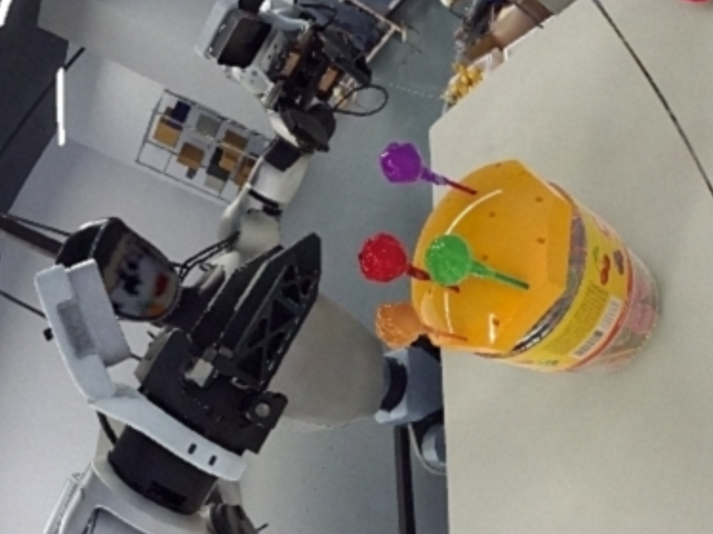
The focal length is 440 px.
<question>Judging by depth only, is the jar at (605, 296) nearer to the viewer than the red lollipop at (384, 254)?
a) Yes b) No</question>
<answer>b)</answer>
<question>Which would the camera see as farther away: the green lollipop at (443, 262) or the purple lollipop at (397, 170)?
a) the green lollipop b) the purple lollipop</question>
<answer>b)</answer>
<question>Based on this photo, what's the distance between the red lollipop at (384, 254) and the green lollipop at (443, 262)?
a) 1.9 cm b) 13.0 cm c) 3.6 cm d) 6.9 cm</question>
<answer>c)</answer>
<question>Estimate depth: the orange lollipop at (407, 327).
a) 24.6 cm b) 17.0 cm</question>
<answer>a)</answer>
